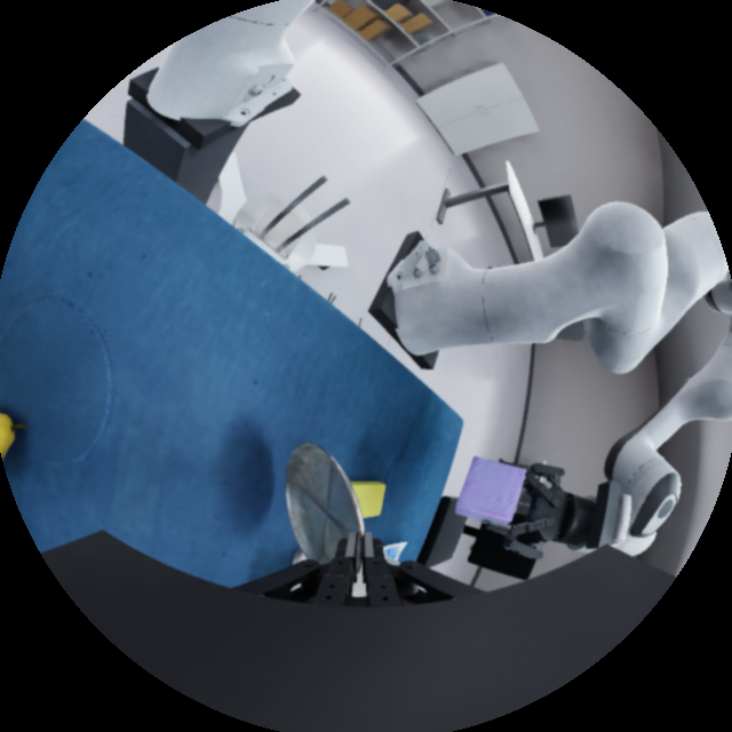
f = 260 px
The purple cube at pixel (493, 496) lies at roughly 0.254 meters from the camera.
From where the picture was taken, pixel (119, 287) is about 0.154 meters away.
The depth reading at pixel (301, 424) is 0.304 meters.
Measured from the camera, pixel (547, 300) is 0.239 meters away.
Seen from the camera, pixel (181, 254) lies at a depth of 0.196 meters.
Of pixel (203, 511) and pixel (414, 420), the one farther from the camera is pixel (414, 420).
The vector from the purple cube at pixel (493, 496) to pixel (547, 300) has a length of 0.237 meters.
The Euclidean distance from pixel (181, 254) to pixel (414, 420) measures 0.443 meters.
